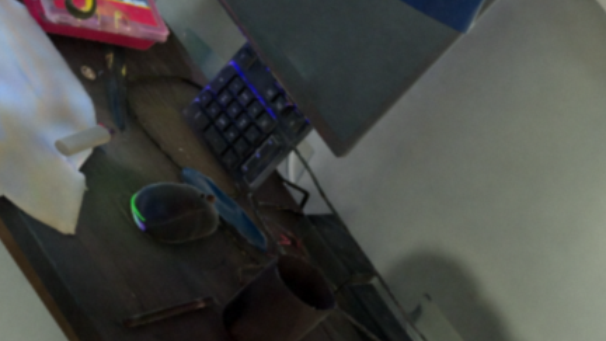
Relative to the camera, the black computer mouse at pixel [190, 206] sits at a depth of 2.43 metres.
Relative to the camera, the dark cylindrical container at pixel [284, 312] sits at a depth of 2.34 metres.
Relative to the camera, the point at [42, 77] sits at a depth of 2.48 metres.
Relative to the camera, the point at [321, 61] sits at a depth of 2.49 metres.
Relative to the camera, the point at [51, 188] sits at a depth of 2.35 metres.
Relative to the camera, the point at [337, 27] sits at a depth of 2.48 metres.
